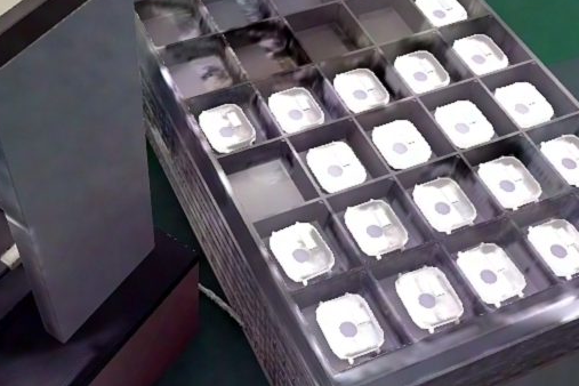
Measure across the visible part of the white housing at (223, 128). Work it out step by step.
Real size ~ 4.0 cm
Edge pixels: (205, 135), (248, 121)
Size in pixels = sqrt((248 - 205)**2 + (135 - 121)**2) = 45 px
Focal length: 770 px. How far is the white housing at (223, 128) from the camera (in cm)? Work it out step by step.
Depth = focal length * real size / size in pixels = 770 * 4.0 / 45 = 68.4 cm
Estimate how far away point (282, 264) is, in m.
0.578
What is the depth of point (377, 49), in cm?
69.8
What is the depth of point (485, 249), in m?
0.595
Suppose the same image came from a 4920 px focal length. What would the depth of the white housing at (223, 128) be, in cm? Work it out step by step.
Depth = focal length * real size / size in pixels = 4920 * 4.0 / 45 = 437.3 cm
